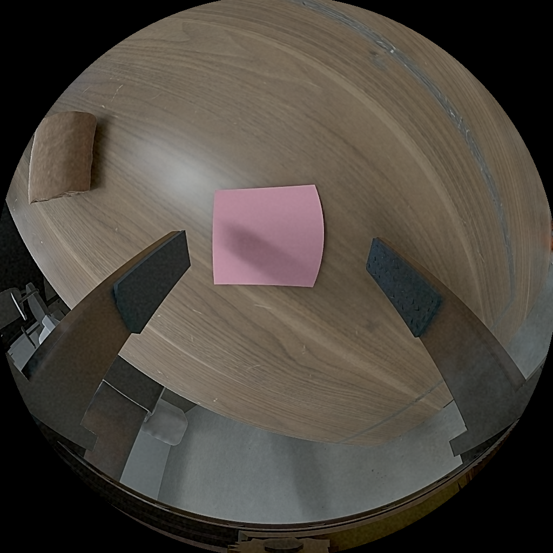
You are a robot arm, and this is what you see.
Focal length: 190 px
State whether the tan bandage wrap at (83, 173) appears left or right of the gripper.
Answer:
left
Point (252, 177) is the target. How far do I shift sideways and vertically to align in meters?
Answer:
left: 0.02 metres / up: 0.03 metres
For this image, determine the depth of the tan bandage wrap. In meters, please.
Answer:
0.09 metres
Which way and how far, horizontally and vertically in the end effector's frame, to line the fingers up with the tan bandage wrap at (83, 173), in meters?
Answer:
left: 0.16 metres / up: 0.07 metres
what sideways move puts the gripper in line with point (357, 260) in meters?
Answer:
right: 0.06 metres
